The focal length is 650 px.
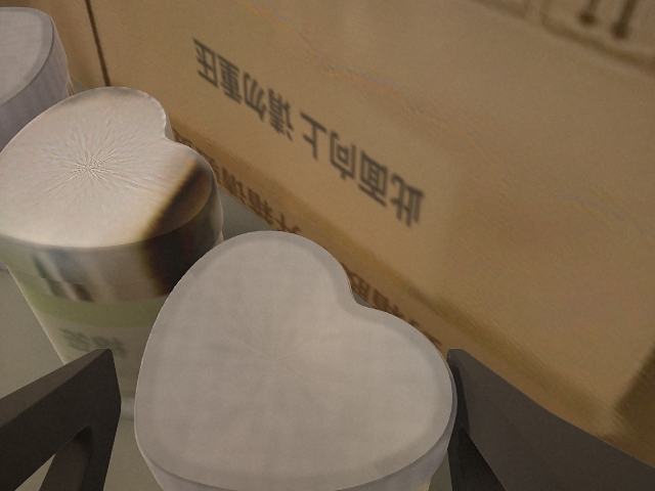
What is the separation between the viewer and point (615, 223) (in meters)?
0.121

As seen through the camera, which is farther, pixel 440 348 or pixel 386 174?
pixel 440 348

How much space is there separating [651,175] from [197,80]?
0.476ft

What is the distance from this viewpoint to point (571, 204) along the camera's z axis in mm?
126

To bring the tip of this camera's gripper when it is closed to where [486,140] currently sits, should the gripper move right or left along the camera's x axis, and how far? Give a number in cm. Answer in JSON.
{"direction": "right", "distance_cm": 4.1}

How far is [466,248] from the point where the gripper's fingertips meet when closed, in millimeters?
58

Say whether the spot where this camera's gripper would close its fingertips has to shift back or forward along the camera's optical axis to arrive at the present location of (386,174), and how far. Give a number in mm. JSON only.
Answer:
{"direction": "forward", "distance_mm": 41}

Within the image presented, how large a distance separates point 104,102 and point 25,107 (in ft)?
0.074

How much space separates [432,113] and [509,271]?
0.040m

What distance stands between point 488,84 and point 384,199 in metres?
0.051

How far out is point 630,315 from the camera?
130 mm

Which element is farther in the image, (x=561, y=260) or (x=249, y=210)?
(x=249, y=210)

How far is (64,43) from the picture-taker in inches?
10.77

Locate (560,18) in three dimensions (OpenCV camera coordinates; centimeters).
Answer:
(3.9, -3.8, 10.9)

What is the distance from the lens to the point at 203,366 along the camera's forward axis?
0.106 metres

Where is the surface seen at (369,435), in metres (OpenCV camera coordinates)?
(0.006, 0.029, 0.098)

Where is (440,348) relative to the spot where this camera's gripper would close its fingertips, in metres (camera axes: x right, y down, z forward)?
(0.041, 0.005, 0.064)

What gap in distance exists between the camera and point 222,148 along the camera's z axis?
0.222 meters

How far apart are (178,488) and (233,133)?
13.6cm

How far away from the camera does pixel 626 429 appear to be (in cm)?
14.7

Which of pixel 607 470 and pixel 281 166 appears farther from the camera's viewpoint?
pixel 281 166

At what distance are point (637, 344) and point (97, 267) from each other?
10.9 centimetres

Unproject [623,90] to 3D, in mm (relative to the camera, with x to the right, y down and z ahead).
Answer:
(48, -25, 107)

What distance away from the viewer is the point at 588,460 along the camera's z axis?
7.3 centimetres

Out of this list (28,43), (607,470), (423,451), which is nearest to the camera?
(607,470)

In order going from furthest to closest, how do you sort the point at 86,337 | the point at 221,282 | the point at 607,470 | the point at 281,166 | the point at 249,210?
the point at 249,210 > the point at 281,166 > the point at 86,337 > the point at 221,282 > the point at 607,470

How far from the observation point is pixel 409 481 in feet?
0.322
